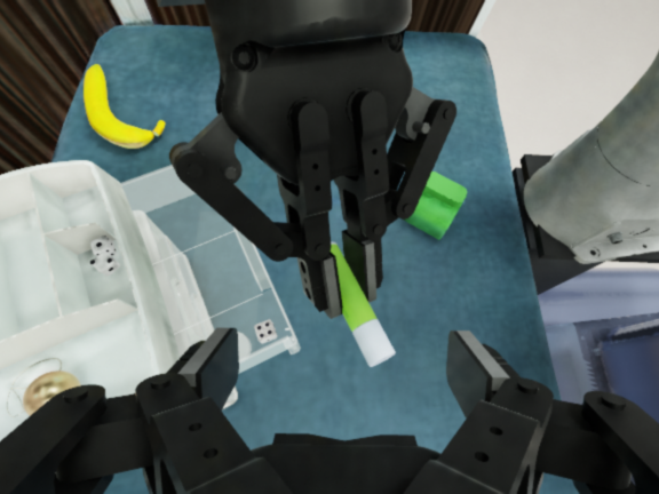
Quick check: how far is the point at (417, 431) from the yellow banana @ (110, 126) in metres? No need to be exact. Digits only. 0.59
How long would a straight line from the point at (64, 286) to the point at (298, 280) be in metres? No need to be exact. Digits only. 0.28
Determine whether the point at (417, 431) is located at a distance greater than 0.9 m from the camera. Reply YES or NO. NO.
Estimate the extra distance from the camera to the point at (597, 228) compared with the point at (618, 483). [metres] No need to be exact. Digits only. 0.38
